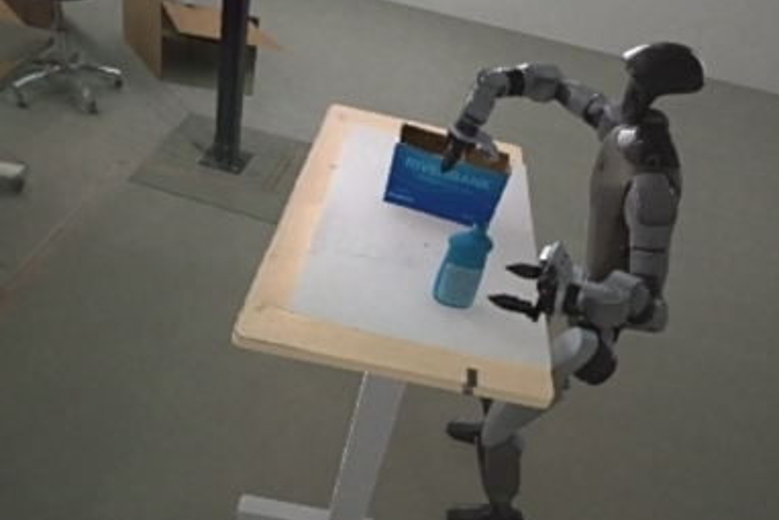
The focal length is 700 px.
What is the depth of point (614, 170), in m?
1.281
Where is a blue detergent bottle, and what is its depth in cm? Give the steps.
Position in the image: (461, 282)
Edges: (444, 257), (482, 270)
Size in pixels = sqrt((482 - 444)^2 + (270 - 257)^2) = 40 px
Physical size ≈ 7.6 cm
Distance from the camera = focal length * physical size / size in pixels = 700 * 7.6 / 40 = 133.0 cm
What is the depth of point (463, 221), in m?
1.594
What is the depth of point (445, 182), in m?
1.535
